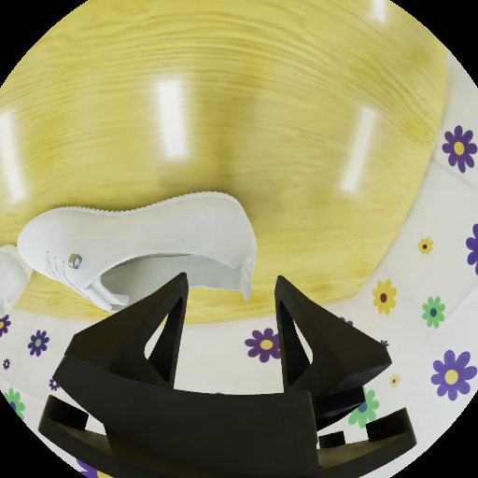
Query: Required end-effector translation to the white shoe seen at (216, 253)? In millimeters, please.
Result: left: 9 millimetres, up: 17 millimetres, forward: 6 millimetres
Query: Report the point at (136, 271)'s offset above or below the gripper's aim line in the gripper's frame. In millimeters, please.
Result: down: 31 millimetres
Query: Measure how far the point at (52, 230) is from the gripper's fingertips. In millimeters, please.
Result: 150 millimetres
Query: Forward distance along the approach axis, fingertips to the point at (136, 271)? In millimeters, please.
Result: 43 millimetres
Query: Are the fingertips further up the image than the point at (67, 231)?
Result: no
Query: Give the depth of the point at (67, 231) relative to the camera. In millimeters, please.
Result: 109 millimetres
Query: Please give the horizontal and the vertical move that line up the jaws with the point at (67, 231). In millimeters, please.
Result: left: 127 millimetres, up: 31 millimetres
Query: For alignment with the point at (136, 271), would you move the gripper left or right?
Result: left
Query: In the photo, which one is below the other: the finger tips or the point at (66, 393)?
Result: the point at (66, 393)
